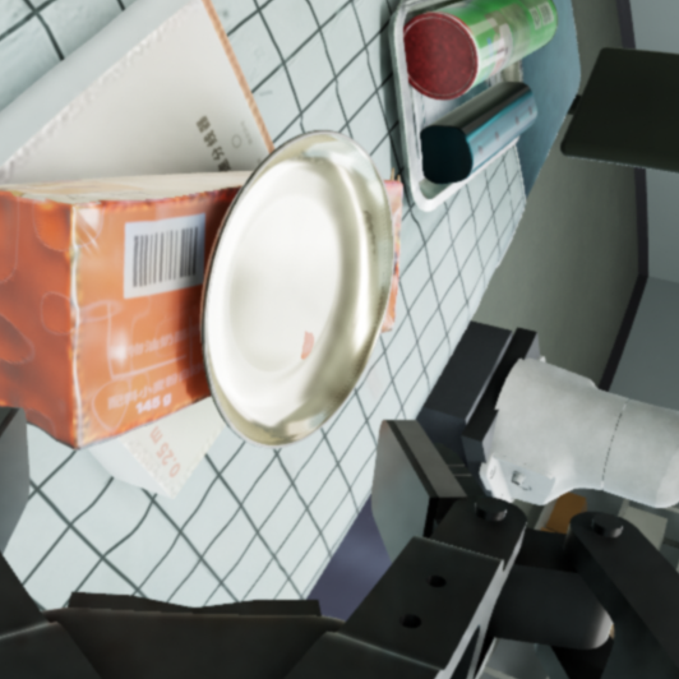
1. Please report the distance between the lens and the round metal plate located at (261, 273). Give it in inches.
12.0 inches
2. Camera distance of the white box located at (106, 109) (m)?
0.285 metres
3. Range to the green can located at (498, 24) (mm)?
544 millimetres
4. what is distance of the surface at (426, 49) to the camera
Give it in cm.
53.1 centimetres
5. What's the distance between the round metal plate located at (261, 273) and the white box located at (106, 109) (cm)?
9.4 centimetres
